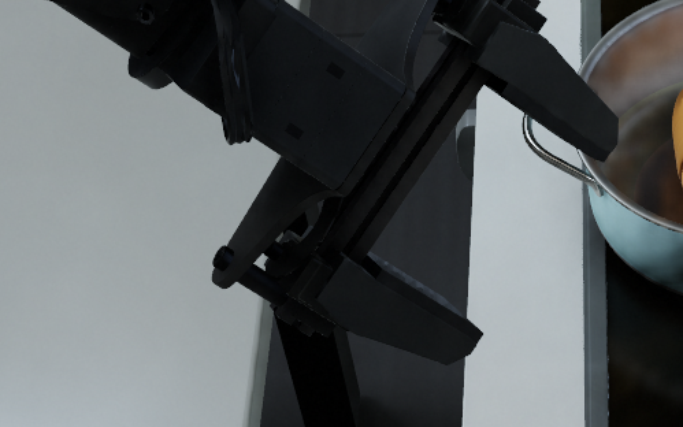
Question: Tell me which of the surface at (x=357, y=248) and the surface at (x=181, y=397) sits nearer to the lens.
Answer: the surface at (x=357, y=248)

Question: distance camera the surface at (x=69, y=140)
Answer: 965 millimetres

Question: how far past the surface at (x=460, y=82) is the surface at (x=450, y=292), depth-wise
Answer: 946 millimetres

